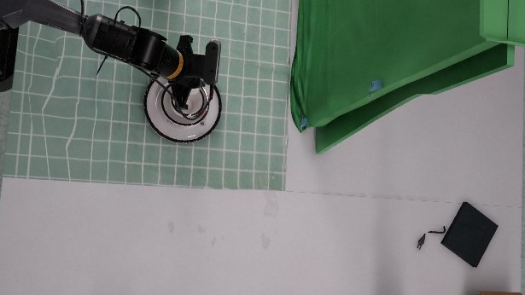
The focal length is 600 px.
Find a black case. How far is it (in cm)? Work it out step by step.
Position in the image: (475, 240)
Edges: (458, 255), (481, 213)
Apparent size = sqrt((481 - 458)^2 + (255 - 213)^2) = 48 px
Physical size: about 14.1 cm
Distance = focal length * physical size / apparent size = 600 * 14.1 / 48 = 176.2 cm
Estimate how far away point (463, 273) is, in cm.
166.9
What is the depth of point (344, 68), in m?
1.290
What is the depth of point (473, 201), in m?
1.701
